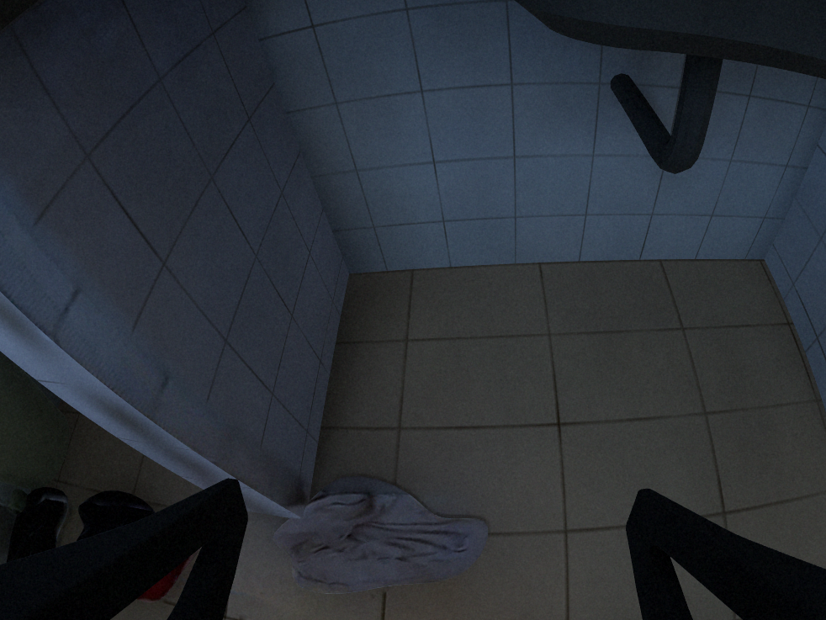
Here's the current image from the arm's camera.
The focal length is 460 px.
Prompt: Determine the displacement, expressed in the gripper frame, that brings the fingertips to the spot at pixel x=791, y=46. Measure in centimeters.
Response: 27.1 centimeters to the right, 20.2 centimeters up, 21.4 centimeters forward.

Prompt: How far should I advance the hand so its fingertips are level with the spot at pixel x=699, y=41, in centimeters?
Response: 23.6 centimeters.

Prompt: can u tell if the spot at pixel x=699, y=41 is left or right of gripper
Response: Right.

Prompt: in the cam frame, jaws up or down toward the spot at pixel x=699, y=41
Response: Up.

